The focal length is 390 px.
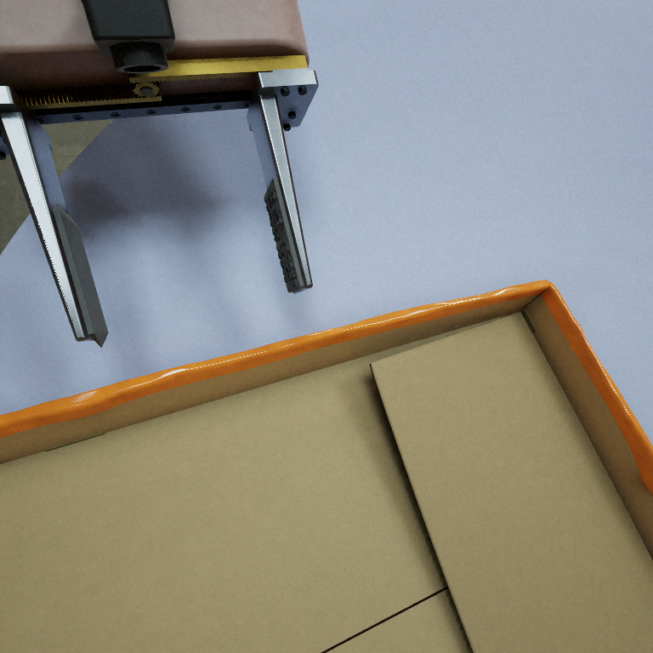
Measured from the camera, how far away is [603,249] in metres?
0.309

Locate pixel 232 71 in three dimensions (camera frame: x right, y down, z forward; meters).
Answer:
(-0.039, -0.105, 0.160)

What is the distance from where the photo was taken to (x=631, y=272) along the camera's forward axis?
1.001ft

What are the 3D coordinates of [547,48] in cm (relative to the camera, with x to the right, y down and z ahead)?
(23.3, -29.3, 40.8)

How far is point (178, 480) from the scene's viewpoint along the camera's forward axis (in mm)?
185

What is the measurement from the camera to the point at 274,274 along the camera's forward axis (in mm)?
243

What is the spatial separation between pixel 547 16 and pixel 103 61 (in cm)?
50.3

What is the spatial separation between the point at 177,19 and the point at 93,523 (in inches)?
8.31

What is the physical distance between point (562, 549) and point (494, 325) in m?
0.126

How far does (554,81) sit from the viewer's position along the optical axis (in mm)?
386

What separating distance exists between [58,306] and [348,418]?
169 millimetres

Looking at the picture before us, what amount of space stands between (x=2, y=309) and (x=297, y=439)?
0.555ft

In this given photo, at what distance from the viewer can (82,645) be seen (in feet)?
0.513

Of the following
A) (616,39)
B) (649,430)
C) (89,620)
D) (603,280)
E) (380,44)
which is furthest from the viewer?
(616,39)

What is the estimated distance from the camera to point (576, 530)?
8.19 inches

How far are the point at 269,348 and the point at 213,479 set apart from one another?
0.228 ft

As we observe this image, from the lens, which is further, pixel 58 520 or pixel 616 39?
pixel 616 39

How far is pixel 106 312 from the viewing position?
21.4cm

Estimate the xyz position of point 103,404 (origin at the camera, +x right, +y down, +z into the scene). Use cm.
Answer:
(-9.6, 3.4, 16.7)

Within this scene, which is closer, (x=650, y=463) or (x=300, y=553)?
(x=300, y=553)

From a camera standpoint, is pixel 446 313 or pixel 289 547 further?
pixel 446 313

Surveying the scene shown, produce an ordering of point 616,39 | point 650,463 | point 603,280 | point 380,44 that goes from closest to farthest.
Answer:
point 650,463 < point 603,280 < point 380,44 < point 616,39

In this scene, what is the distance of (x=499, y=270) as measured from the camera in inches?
11.01
